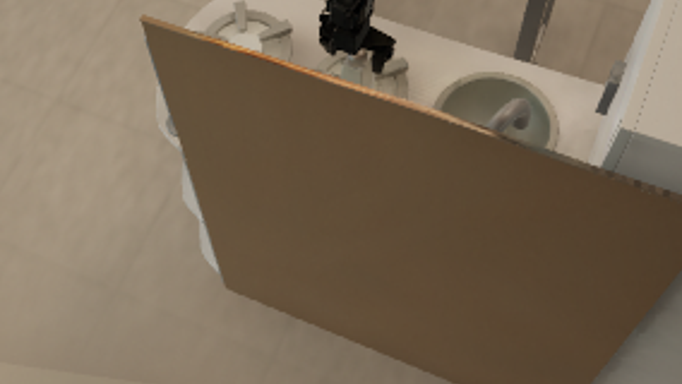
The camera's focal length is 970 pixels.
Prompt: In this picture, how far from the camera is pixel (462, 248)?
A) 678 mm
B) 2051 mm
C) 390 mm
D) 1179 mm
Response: D

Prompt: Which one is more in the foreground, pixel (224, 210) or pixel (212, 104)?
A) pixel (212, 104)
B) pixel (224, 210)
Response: A

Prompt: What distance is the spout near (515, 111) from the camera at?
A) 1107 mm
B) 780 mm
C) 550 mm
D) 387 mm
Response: A

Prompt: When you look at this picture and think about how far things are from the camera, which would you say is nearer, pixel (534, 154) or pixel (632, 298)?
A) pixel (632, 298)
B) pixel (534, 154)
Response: B

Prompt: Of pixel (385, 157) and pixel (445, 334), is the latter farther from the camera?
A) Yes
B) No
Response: A

